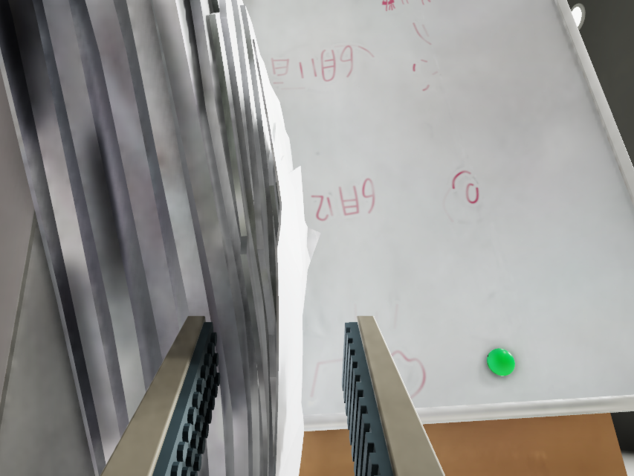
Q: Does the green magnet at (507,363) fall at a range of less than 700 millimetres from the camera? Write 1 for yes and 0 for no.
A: 1
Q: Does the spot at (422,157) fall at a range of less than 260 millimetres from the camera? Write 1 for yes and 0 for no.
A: 0
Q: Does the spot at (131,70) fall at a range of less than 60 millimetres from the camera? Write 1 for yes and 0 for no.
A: 0
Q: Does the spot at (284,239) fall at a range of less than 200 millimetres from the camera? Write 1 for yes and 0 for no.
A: 1
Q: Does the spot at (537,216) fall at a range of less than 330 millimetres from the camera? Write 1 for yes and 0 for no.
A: 0
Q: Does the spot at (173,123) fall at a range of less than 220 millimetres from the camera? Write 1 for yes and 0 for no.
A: 1
